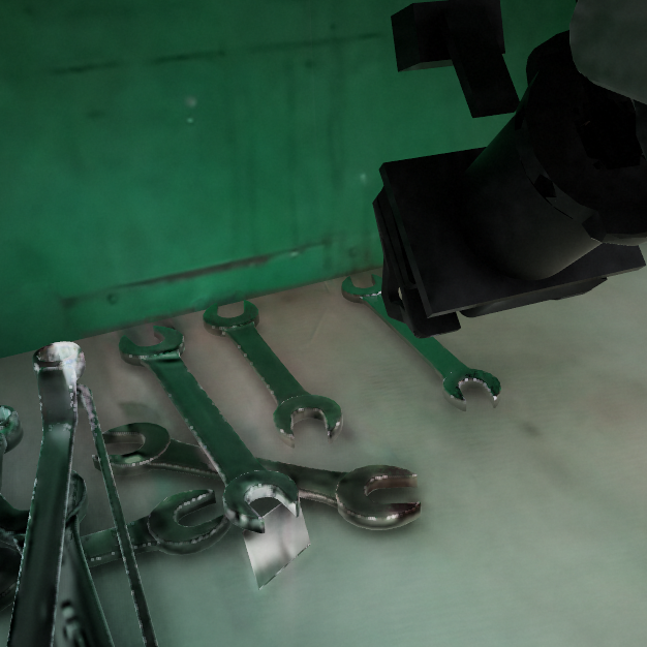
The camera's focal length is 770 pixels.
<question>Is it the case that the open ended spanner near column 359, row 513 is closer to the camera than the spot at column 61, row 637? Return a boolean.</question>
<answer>False</answer>
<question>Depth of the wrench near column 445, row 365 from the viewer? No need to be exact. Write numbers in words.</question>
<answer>Sixteen inches</answer>
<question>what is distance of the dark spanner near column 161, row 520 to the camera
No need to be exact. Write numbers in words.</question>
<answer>Twelve inches</answer>
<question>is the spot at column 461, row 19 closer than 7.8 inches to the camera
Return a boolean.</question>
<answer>False</answer>
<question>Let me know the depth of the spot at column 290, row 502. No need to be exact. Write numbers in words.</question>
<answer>Twelve inches</answer>
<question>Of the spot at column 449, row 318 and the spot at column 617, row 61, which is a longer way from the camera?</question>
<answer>The spot at column 449, row 318</answer>
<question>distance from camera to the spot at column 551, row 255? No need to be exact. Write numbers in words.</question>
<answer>Eleven inches</answer>
